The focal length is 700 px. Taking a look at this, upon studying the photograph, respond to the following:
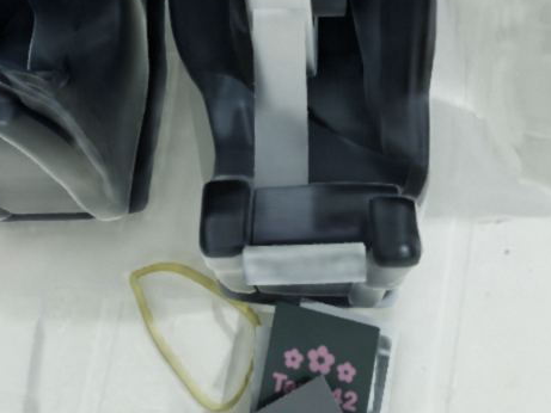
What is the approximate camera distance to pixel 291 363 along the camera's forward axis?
0.251 metres

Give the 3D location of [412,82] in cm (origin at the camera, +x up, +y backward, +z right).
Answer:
(3.8, -21.5, 4.3)

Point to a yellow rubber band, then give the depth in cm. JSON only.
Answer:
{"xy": [172, 357], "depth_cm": 26.4}

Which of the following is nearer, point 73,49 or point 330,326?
point 73,49

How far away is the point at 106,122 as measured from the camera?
249 mm

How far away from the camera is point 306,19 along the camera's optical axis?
181 mm

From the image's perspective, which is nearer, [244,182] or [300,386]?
[244,182]

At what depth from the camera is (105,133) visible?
9.80 inches

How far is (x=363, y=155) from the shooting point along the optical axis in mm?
217

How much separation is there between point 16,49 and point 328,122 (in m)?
0.108

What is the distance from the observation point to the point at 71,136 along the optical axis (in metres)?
0.186

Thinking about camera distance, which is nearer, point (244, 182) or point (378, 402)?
point (244, 182)

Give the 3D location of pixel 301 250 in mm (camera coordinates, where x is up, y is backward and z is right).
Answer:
(-10, -157, 6)

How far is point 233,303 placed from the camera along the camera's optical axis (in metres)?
0.266

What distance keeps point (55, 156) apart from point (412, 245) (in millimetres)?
97

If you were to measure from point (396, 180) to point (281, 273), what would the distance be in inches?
2.30

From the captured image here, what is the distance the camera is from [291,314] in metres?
0.254

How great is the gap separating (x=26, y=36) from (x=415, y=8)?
0.138m
